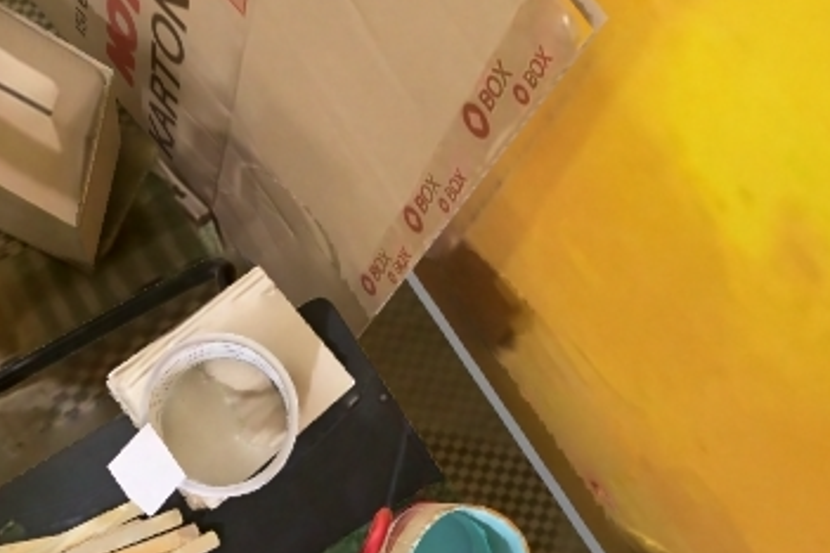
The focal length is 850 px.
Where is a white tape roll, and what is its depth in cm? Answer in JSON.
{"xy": [150, 490], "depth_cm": 49.0}
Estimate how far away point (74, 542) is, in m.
0.57
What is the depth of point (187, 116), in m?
0.78
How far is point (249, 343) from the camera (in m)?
0.52
